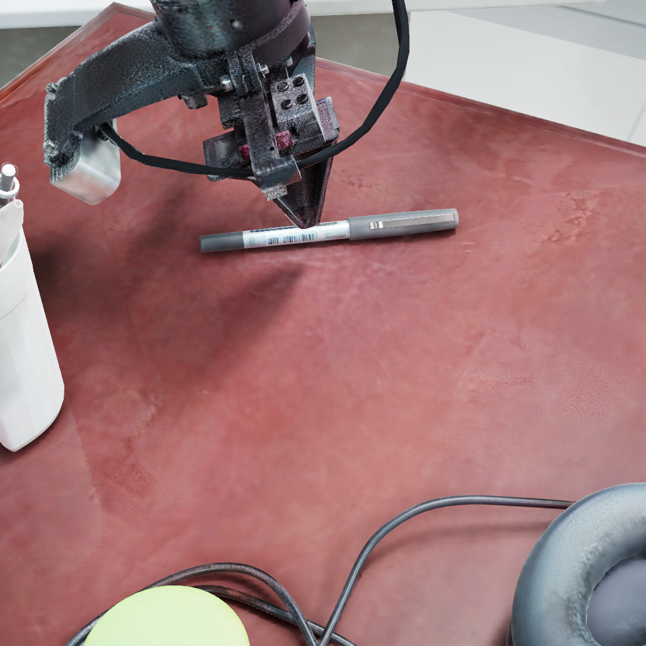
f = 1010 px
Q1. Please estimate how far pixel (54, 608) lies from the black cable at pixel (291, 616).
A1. around 9.1 centimeters

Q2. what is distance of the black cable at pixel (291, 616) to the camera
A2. around 37.6 centimeters

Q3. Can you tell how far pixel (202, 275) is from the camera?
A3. around 51.3 centimeters

